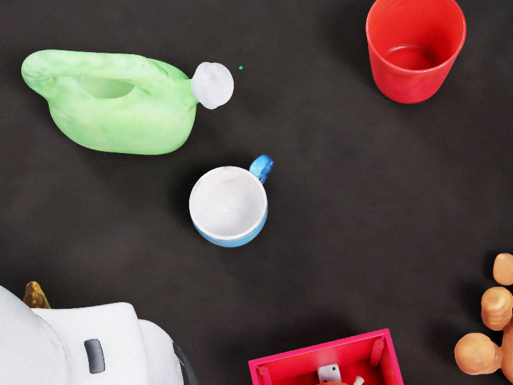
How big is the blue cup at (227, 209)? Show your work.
Actual span ~ 6.2 cm
Edges: (223, 246), (233, 166)
Span in the image = sqrt((233 - 223)**2 + (246 - 166)**2) = 81 px
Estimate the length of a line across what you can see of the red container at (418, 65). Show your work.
Actual span ~ 6.9 cm
Edges: (368, 51), (459, 51)
Span in the image = 459 - 368 = 91 px
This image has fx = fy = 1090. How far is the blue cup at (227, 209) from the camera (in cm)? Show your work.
Depth = focal length * actual span / span in the image = 1090 * 6.2 / 81 = 83.4 cm
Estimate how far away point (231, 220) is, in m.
0.884
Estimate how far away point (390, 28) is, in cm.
90.1
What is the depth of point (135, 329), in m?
0.684
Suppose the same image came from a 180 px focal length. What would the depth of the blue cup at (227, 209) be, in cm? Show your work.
Depth = focal length * actual span / span in the image = 180 * 6.2 / 81 = 13.8 cm
